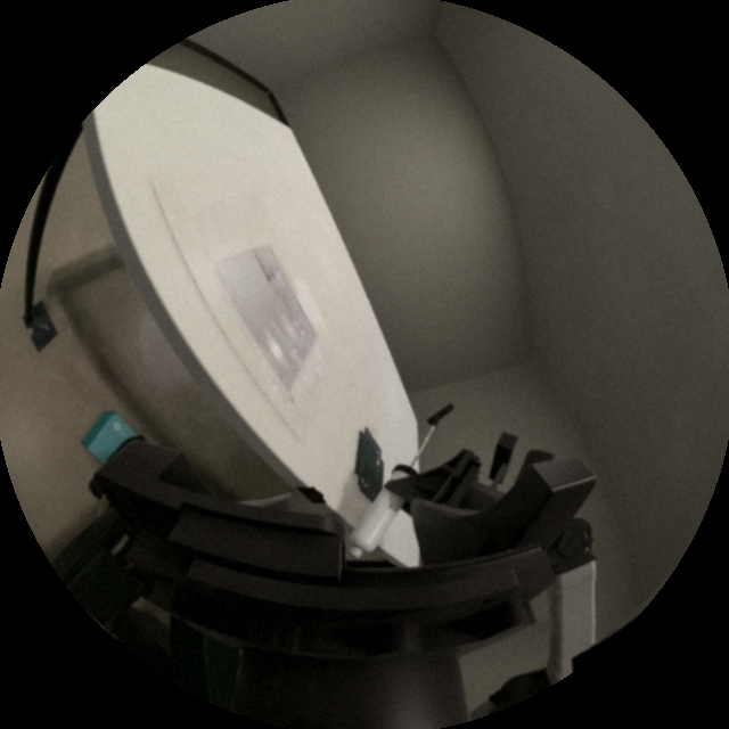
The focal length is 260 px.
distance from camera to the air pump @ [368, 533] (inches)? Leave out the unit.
10.5
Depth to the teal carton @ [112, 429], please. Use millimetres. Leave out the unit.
486
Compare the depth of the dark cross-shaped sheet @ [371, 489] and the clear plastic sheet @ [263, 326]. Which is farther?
dark cross-shaped sheet
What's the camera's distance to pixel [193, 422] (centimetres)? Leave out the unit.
84.7
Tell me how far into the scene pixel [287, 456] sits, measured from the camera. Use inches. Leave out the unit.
11.1
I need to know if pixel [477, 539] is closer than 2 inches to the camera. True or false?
False.
